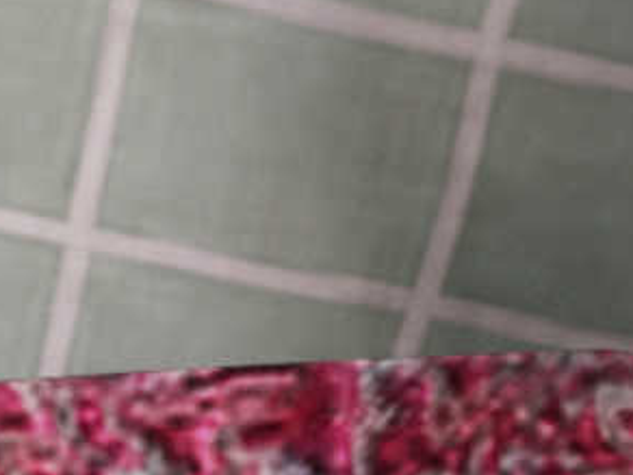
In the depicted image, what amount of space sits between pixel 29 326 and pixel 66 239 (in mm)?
14

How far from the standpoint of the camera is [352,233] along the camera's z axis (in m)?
0.236

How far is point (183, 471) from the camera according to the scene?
0.140 m

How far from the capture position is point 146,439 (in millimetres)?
138

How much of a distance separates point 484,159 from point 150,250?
0.046 meters

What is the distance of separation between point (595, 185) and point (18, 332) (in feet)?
0.264

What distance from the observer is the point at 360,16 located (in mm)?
224

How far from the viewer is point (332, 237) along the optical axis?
0.776 feet

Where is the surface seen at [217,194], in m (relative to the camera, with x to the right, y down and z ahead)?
(-0.013, -0.006, 0.234)

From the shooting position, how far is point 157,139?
0.757ft

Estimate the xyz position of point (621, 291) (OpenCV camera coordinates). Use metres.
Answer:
(0.041, 0.007, 0.239)

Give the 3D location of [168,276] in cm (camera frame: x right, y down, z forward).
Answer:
(-2.0, 0.5, 23.9)

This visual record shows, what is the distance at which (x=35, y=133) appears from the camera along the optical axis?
0.230m

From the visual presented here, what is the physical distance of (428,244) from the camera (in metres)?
0.237

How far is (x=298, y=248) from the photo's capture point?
0.237 metres
